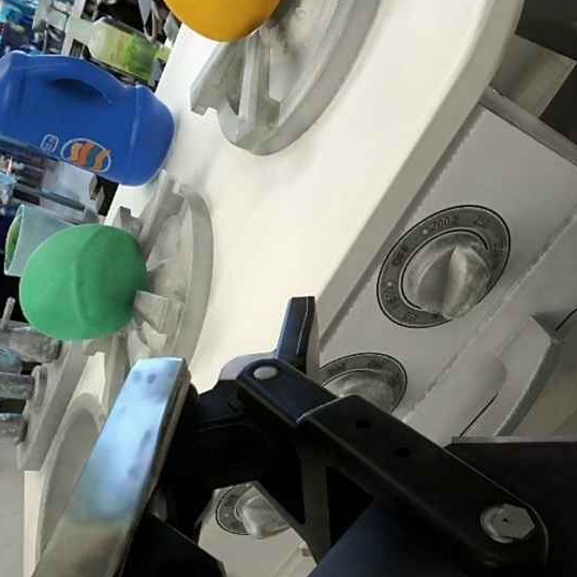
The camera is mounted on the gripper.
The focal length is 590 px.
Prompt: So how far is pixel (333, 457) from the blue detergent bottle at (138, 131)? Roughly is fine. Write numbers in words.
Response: thirty-three centimetres

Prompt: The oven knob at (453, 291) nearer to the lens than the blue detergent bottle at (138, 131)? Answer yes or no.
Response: yes

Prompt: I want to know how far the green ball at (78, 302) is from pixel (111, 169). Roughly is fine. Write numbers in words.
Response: thirteen centimetres

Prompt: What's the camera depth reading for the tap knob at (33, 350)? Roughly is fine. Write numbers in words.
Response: forty-seven centimetres

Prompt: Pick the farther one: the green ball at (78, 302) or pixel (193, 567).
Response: the green ball at (78, 302)

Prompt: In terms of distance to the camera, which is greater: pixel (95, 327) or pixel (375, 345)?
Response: pixel (95, 327)

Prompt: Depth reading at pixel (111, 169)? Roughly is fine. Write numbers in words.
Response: forty centimetres

